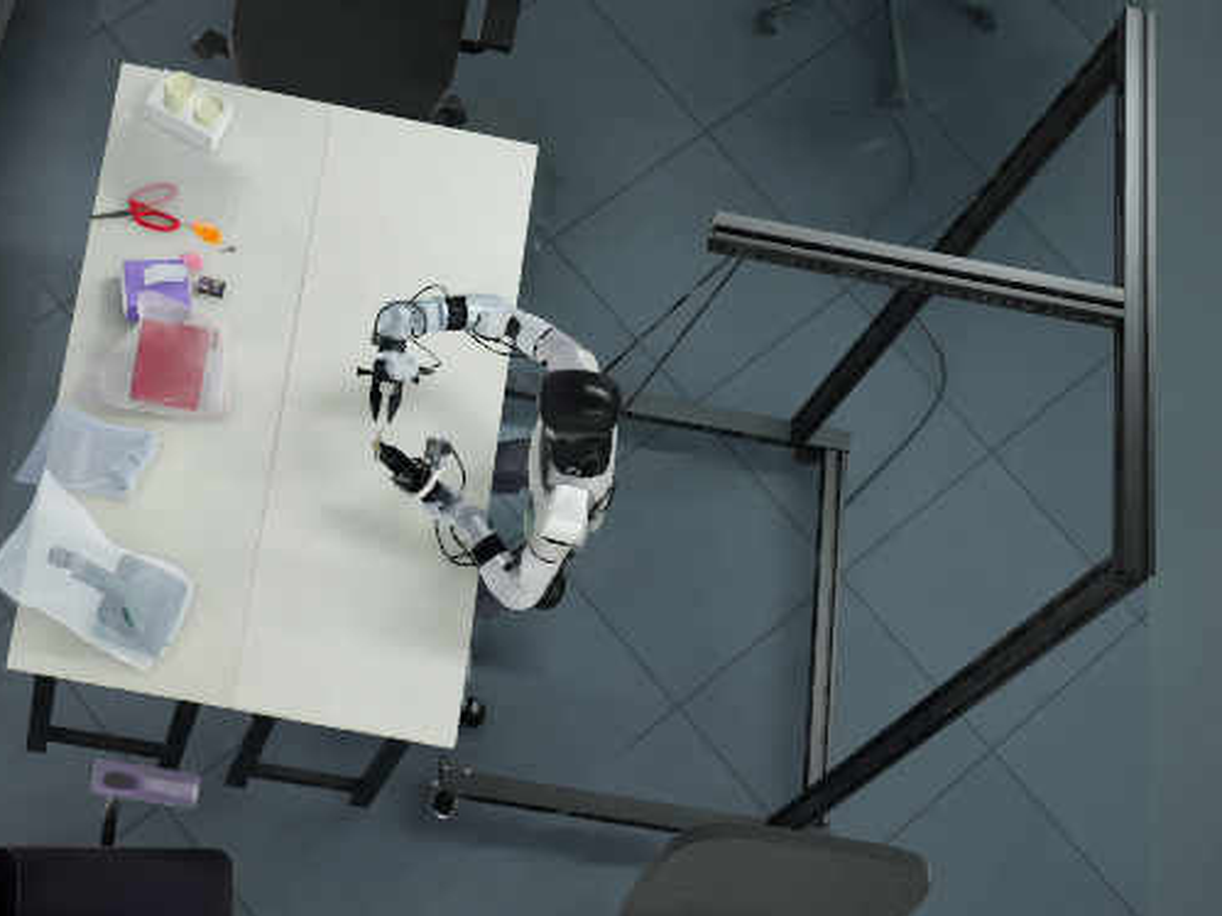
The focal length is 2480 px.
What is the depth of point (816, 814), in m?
4.854
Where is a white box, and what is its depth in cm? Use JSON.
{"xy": [167, 121], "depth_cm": 466.6}
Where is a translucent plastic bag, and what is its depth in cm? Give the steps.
Location: (150, 175)
Edge pixels: (110, 149), (235, 198)
Apparent span = sqrt((235 - 110)^2 + (198 - 149)^2) = 134 px
Physical span: about 25.1 cm
Depth = focal length * physical span / apparent span = 2480 * 25.1 / 134 = 464.5 cm
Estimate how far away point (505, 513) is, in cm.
538.0
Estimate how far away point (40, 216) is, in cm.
542.8
